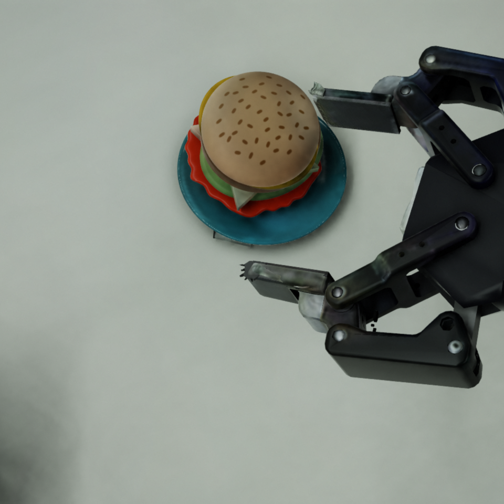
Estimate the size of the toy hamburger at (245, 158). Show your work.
Physical size ~ 8.0 cm
Endpoints: (218, 200), (295, 84)
Size in pixels = sqrt((295 - 218)**2 + (200 - 84)**2) = 139 px
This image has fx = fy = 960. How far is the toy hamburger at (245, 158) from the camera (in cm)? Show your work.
Distance from the camera = focal length * physical size / size in pixels = 960 * 8.0 / 139 = 55.3 cm
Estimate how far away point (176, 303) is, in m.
0.542
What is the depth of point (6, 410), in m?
0.511
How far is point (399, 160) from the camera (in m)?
0.591
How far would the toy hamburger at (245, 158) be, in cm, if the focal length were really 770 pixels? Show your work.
Distance from the camera = focal length * physical size / size in pixels = 770 * 8.0 / 139 = 44.3 cm
